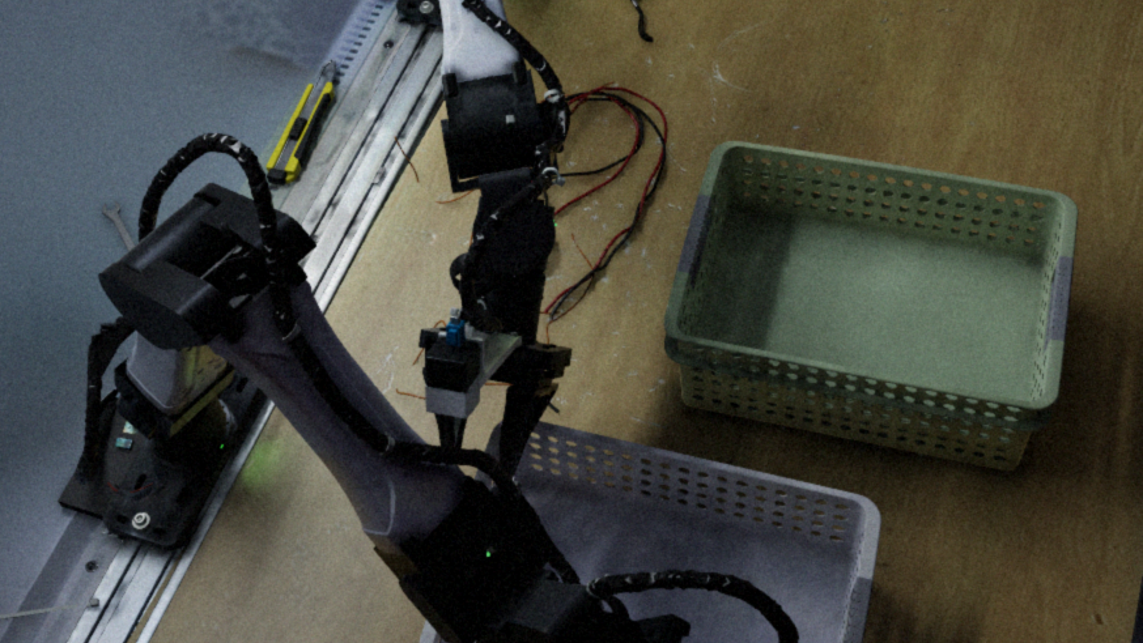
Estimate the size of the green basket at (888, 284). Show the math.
Real span ≈ 29.5 cm
Edge pixels: (684, 245), (1068, 312)
Span in the image = √((1068 − 684)² + (312 − 245)²) = 390 px
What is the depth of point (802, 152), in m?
1.333
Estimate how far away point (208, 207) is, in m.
0.996
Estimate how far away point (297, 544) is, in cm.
128.6
